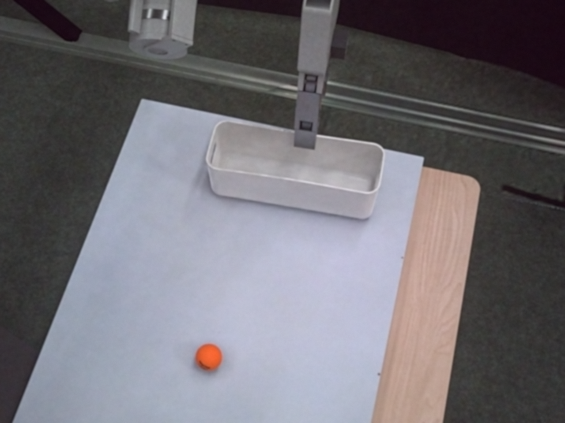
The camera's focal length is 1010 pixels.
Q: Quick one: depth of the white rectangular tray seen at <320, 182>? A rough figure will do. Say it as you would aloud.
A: six feet
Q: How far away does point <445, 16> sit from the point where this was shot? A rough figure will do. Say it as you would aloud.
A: eight feet
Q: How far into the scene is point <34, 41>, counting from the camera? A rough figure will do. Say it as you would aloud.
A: nine feet
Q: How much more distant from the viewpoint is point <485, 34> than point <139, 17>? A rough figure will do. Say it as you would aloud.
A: four feet
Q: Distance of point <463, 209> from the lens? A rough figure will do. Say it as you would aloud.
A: six feet
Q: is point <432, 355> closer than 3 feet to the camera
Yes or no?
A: no
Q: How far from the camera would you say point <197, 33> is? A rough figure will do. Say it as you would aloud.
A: nine feet
